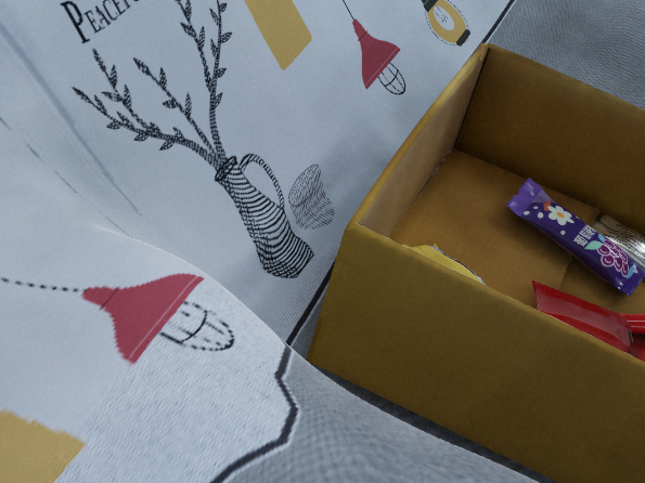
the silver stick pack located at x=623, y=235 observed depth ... 0.880 m
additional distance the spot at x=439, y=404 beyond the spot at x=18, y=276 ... 0.184 m
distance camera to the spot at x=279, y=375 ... 0.534 m
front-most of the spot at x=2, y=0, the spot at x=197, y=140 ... the spot at x=2, y=0
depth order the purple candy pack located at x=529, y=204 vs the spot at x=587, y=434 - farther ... the purple candy pack located at x=529, y=204
